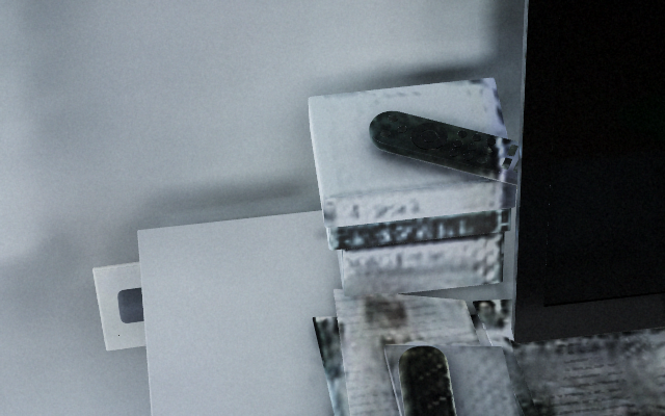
What depth does the camera see the elongated rounded bar seen at <419, 363> at, in centimeters?
186 cm
What is the depth value of the dark remote seen at <459, 154>, in centimeters?
183 cm
Tell me how far into the scene point <531, 355> sits, measured from the camera. Answer in centimeters.
189 cm
Camera-to-point <325, 175> range, in centimeters?
184 cm
Give the depth of point <267, 179> relative to the camera. Answer in centimeters.
201 cm
Camera distance of point <211, 17>, in centimeters?
186 cm
Determine whether point <251, 172> is positioned at a distance of less than 500 cm from the camera.
yes
What's the distance to point <61, 282> from the camera position, in centimeters?
207 cm
